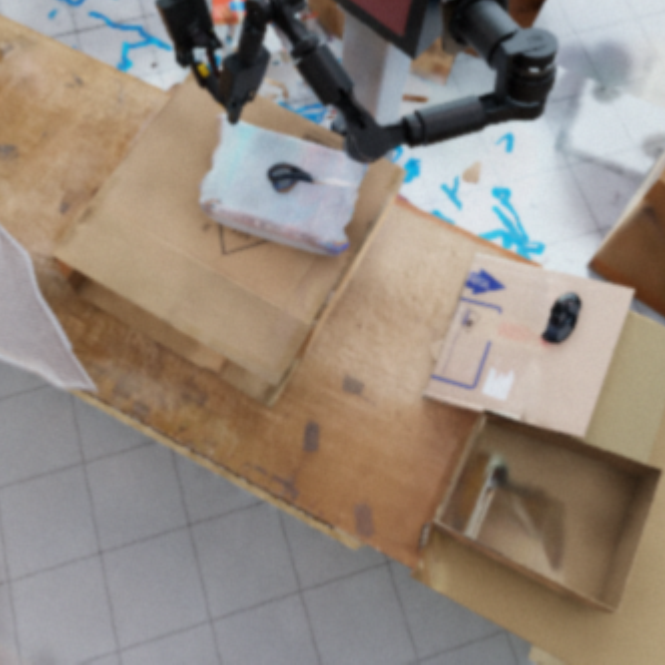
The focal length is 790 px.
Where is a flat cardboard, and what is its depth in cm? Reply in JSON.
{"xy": [493, 371], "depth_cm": 191.6}
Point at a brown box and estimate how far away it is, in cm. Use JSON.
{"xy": [653, 251], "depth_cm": 271.7}
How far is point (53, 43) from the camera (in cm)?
234.1
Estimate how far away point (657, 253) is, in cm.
271.1
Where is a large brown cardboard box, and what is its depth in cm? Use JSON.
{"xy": [175, 257], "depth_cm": 176.2}
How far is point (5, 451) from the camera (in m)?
2.74
